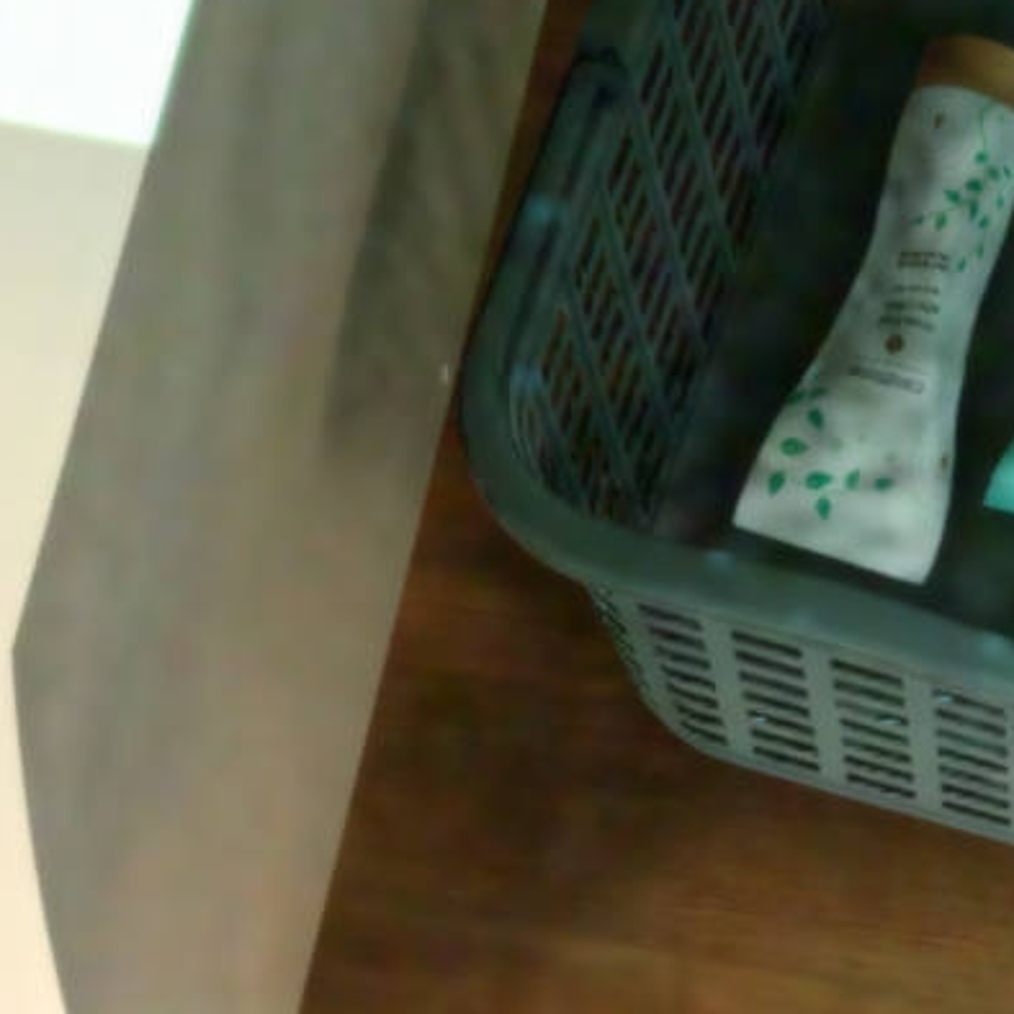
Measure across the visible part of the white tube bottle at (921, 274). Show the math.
Actual size ≈ 20.4 cm
Endpoints: (828, 555), (999, 43)
Apparent size = √((999 - 828)² + (555 - 43)²) = 540 px
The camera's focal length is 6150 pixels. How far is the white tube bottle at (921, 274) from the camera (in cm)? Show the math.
Depth = focal length · actual size / apparent size = 6150 · 20.4 / 540 = 232.3 cm
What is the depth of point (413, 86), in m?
2.154
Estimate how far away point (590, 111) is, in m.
2.074
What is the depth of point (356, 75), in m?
2.031
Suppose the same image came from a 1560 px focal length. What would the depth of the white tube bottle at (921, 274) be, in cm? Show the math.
Depth = focal length · actual size / apparent size = 1560 · 20.4 / 540 = 58.9 cm
